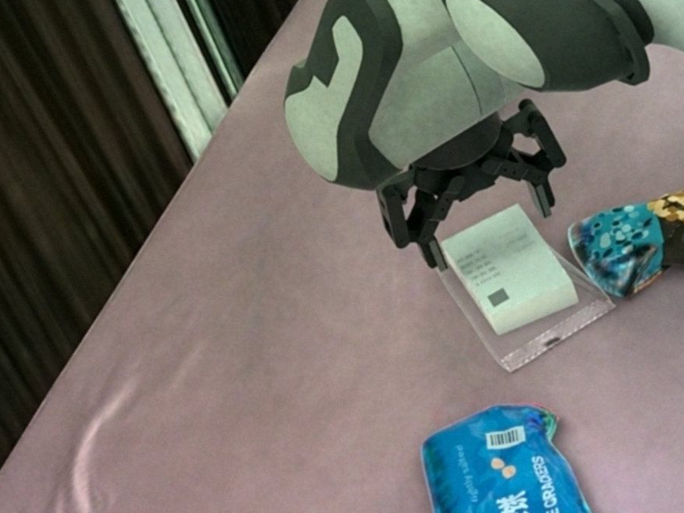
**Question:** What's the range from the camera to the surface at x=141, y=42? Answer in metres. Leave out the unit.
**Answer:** 2.05

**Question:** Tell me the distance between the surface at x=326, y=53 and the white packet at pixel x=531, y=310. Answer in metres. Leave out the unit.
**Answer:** 0.41

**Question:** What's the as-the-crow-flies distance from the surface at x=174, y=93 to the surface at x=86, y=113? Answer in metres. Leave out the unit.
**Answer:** 0.11

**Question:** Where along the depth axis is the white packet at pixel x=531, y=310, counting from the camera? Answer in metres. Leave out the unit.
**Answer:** 1.75

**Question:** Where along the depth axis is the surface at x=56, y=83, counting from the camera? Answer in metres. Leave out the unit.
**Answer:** 1.98

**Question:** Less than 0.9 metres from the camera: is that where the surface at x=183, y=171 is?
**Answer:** Nope

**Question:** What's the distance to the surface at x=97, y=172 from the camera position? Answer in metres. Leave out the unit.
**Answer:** 2.05

